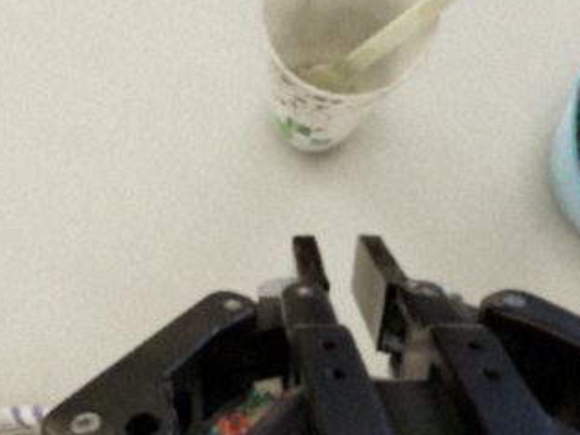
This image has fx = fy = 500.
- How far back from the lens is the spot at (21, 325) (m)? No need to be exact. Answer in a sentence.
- The spot at (21, 325) has a depth from the camera of 0.32 metres.
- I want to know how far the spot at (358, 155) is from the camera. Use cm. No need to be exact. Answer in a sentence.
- In this image, the depth of the spot at (358, 155) is roughly 37 centimetres.
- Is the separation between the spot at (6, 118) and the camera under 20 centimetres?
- Nope.
